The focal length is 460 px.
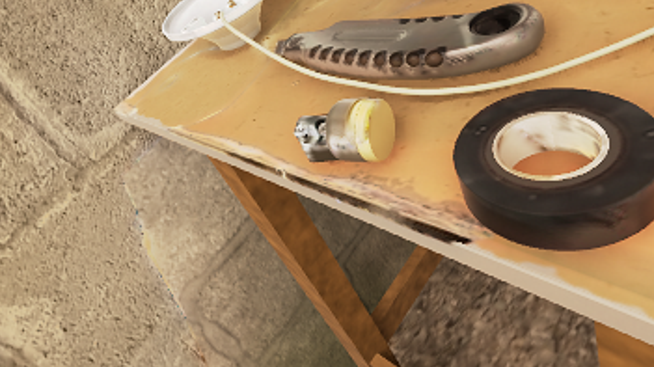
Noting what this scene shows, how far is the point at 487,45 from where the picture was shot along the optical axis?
221mm

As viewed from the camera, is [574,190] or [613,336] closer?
[574,190]

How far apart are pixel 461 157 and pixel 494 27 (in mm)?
95

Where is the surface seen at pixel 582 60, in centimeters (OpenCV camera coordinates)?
(10.4, -5.3, 21.3)

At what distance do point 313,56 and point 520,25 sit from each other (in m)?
0.109

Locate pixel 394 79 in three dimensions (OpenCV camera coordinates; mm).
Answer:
(34, -56, 251)

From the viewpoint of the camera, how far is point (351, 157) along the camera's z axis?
20.8 centimetres

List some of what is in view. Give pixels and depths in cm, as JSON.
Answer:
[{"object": "silver utility knife", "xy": [502, 28], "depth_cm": 23.6}, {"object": "black tape roll", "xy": [640, 148], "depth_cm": 15.7}]

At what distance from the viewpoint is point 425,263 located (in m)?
0.756

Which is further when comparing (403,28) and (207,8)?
(207,8)

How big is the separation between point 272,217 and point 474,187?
1.017ft

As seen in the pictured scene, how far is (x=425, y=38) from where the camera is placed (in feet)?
0.786

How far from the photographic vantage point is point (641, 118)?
6.44 inches

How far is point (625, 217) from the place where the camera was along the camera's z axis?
0.498 ft

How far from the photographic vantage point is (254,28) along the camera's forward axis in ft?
1.176

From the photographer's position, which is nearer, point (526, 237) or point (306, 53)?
point (526, 237)

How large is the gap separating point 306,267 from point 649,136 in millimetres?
391

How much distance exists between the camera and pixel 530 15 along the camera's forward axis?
0.221m
